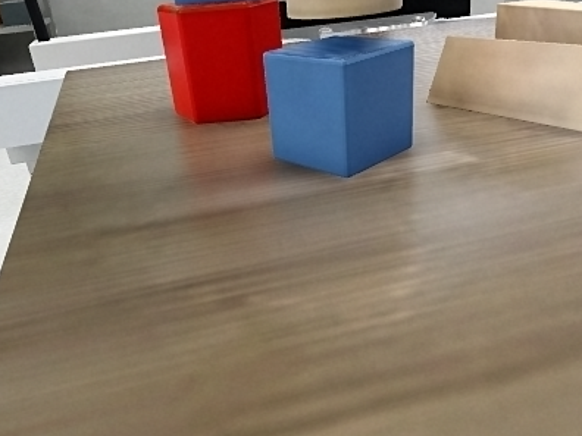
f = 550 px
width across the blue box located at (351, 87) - 1.5 inches
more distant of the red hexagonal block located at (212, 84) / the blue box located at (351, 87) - the red hexagonal block
